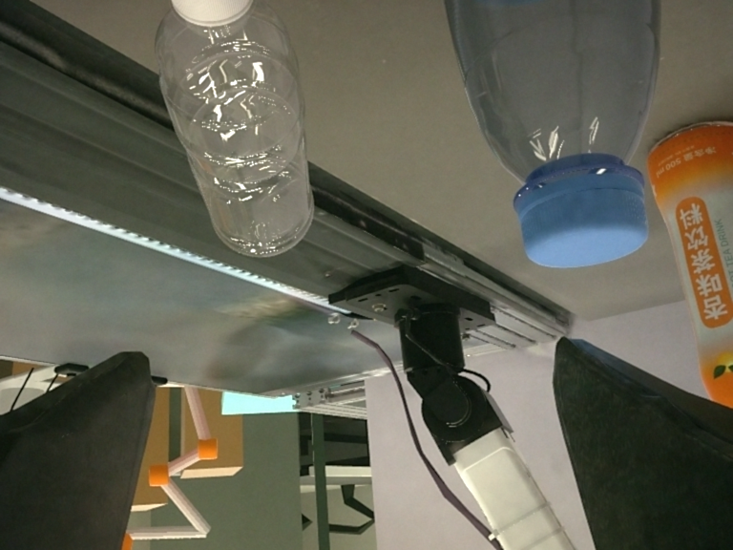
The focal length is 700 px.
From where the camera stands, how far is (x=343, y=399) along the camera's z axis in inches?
52.29

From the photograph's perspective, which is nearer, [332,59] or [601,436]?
[601,436]

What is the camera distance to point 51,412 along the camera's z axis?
103 millimetres

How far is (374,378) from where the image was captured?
3.720ft

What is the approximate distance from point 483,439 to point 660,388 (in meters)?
0.540

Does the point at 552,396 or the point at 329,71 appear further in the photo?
the point at 552,396

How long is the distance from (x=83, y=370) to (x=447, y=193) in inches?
23.24

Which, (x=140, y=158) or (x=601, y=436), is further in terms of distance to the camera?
(x=140, y=158)

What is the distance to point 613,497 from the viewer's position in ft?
0.393

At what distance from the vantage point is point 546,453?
94.4 centimetres

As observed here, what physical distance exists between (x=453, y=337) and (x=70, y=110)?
421mm

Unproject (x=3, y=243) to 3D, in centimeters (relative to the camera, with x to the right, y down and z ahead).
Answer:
(-27.3, -2.4, 52.5)

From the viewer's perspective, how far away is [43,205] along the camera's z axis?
0.464 metres

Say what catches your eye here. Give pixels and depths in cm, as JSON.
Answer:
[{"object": "clear plastic bottle", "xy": [261, 183], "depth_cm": 34.5}]

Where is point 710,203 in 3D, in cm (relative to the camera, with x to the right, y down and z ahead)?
(20.8, -4.3, 42.2)

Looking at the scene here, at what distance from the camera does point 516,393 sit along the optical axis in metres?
0.988

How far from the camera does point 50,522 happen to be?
9.9 cm

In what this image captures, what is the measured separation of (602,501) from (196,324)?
67.5 centimetres
